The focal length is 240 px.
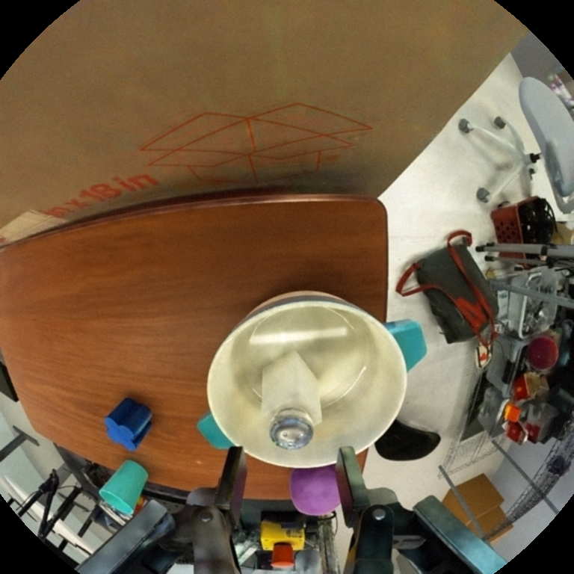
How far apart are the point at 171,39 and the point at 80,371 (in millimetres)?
313

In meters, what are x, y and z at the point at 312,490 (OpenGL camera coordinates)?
(0.022, -0.180, -0.162)

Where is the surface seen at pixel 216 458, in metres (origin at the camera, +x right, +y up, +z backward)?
(-0.077, -0.187, -0.213)

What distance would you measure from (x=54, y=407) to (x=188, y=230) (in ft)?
1.17

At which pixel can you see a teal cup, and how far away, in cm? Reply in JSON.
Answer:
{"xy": [130, 474], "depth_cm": 19.6}

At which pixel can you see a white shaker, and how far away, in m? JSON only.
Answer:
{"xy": [297, 392], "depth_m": 0.133}

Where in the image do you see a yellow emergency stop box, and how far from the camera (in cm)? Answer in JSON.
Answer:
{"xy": [291, 533], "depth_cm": 24.7}

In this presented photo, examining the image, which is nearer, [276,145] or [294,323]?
[276,145]

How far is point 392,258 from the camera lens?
0.93 metres

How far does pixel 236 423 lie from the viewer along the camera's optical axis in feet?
0.50

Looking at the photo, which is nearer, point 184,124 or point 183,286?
point 184,124

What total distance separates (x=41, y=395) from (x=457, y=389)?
1.61 metres

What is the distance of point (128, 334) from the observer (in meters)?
0.19

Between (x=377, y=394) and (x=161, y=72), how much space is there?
0.786ft

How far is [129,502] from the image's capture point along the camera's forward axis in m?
0.16

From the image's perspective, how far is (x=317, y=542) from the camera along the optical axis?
0.918 feet

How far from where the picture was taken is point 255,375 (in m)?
0.19

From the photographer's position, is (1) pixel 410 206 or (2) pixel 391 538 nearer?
(2) pixel 391 538

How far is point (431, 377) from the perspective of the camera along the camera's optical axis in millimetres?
1022

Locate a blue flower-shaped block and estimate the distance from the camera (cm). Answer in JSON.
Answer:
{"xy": [131, 419], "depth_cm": 17.6}

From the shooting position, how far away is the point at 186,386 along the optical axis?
0.20m
